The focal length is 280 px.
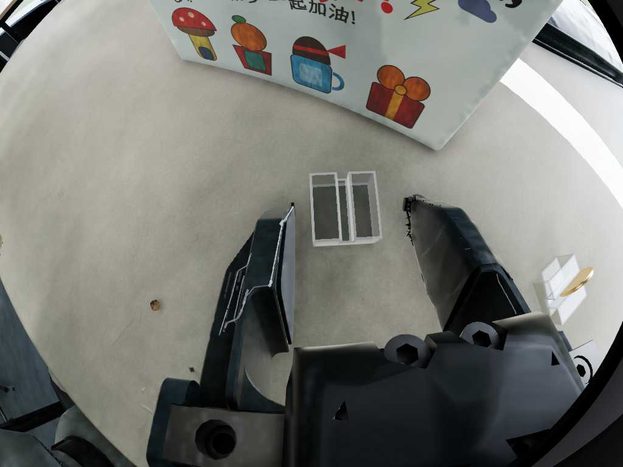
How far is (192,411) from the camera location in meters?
0.03

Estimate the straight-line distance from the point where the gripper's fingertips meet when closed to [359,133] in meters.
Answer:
0.05

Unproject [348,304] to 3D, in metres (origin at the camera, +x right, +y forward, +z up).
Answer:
(0.017, 0.119, -0.031)

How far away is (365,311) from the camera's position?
0.12m

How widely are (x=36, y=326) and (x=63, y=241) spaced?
71 millimetres

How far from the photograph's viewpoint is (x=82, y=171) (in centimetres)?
13.5

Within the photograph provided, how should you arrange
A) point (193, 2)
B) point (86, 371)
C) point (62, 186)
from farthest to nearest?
point (62, 186)
point (86, 371)
point (193, 2)

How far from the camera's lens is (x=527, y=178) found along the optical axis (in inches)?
5.01

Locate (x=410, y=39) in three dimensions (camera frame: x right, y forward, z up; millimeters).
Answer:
(34, 74, 67)

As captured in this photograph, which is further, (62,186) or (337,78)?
(62,186)

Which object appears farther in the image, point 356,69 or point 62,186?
point 62,186

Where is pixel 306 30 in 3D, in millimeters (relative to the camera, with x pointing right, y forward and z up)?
(-2, 91, 82)

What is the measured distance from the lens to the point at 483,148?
0.13 metres

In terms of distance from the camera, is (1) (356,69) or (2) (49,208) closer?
(1) (356,69)

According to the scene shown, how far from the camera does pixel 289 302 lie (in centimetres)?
7.2

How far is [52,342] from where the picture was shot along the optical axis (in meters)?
0.12

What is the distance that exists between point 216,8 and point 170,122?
71 millimetres

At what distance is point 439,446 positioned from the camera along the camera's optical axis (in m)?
0.02

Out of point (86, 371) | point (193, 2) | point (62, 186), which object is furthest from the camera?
point (62, 186)

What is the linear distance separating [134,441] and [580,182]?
0.34m

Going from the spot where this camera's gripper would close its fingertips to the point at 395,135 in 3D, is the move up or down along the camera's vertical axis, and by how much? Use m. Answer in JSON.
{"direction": "up", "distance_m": 0.040}

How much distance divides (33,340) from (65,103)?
7.50 inches

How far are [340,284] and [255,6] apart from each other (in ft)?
0.42

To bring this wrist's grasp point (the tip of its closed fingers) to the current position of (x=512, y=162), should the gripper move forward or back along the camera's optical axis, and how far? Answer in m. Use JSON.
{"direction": "forward", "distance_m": 0.023}

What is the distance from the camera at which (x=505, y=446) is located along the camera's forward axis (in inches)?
0.62

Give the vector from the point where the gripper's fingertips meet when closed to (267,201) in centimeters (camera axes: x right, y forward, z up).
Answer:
(-3.5, 2.2, 0.4)

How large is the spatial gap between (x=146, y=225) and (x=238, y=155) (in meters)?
0.06
